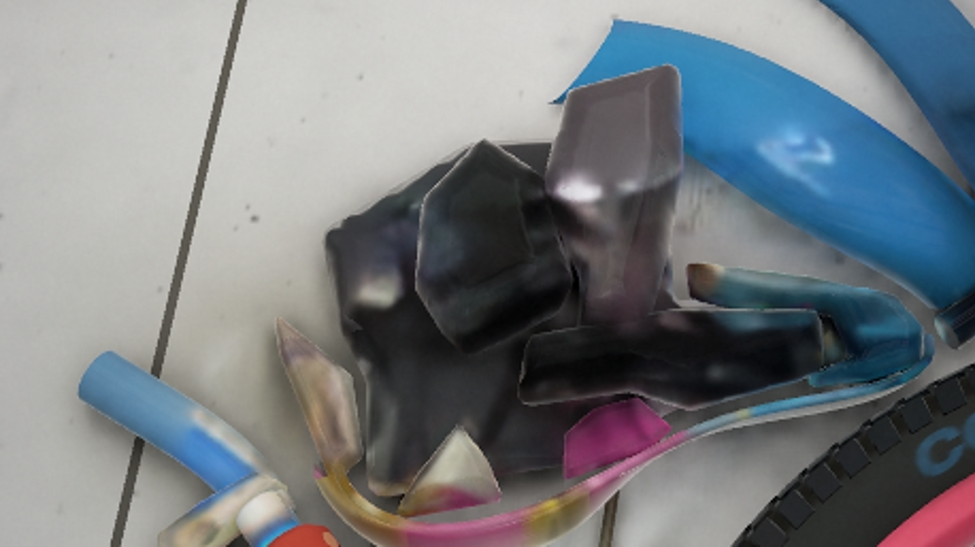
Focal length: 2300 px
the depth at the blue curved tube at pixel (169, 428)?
Approximately 956 mm
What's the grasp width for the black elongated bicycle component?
Approximately 38 mm
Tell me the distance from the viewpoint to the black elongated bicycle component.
Approximately 920 mm
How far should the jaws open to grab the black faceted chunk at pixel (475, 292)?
Approximately 63 mm
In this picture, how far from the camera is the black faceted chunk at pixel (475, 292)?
Approximately 926 mm
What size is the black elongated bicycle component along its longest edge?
Approximately 121 mm
